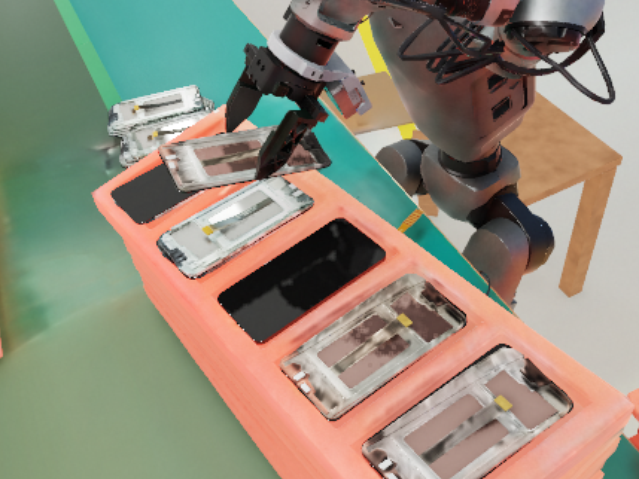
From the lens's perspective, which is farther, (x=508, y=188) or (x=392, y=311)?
(x=508, y=188)

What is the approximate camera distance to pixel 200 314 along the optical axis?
2.176 feet

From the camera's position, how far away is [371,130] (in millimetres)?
2350

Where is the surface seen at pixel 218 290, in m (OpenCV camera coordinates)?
(-0.097, 0.049, 0.683)

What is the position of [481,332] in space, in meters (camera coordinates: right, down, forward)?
(0.137, 0.079, 0.617)

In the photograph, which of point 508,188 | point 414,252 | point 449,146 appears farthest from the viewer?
point 508,188

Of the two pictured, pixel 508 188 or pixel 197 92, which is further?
pixel 197 92

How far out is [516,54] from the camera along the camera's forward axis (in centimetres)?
72.0

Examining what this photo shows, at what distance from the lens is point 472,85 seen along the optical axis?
2.875 feet

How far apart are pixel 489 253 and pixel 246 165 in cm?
53.4

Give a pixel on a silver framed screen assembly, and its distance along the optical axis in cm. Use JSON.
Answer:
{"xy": [209, 156], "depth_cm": 67.9}

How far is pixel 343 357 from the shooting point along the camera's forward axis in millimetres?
615

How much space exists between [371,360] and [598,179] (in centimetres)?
111.2

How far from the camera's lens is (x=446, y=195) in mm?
1133

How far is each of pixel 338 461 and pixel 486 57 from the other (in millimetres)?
394

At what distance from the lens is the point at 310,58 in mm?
618

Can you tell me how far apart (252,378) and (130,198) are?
27.5 cm

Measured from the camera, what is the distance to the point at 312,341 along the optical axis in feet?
2.05
